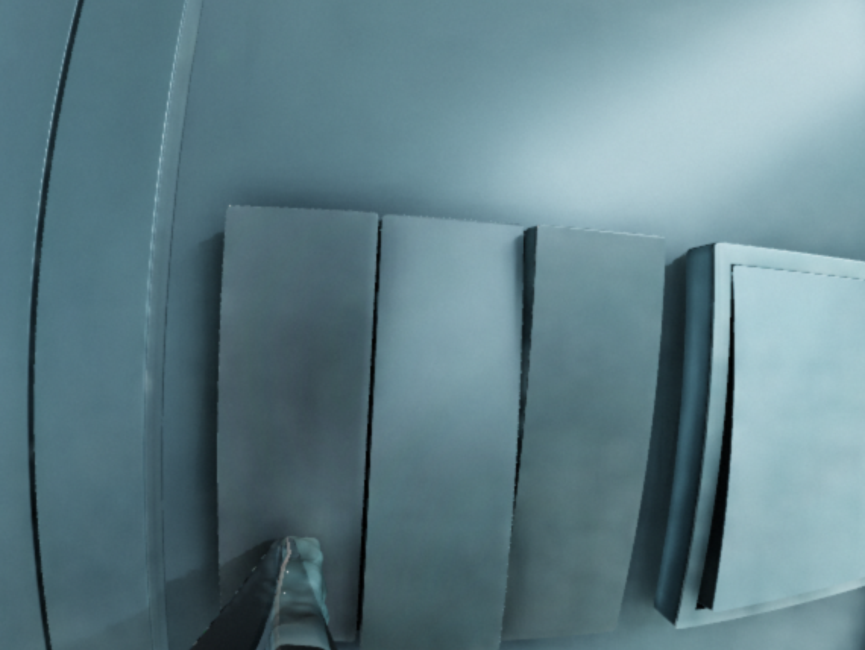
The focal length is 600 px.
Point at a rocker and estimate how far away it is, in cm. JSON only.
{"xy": [279, 275], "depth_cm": 10.6}
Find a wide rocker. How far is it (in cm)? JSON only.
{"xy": [814, 381], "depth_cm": 10.9}
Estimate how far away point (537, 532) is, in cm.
10.9
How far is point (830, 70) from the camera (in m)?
0.127
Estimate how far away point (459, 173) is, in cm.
12.1
